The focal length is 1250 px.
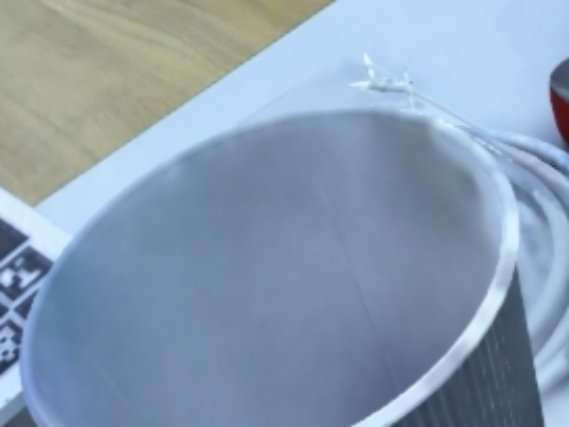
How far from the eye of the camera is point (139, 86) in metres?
0.660

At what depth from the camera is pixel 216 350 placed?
290 mm

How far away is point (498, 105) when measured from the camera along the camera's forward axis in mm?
473

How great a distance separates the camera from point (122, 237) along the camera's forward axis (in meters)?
0.267

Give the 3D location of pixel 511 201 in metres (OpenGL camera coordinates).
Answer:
(0.040, 0.002, -0.222)

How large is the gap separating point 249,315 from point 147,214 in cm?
3.8

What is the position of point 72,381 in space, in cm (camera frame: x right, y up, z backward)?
(-4.2, -3.4, -24.8)

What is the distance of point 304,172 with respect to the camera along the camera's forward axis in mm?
274

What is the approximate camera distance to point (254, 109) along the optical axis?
1.735ft

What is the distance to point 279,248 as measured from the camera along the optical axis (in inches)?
11.22

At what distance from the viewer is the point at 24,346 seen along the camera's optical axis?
238mm

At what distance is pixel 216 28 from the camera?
26.73 inches

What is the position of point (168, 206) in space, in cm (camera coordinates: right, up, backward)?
(-2.5, 0.2, -27.2)
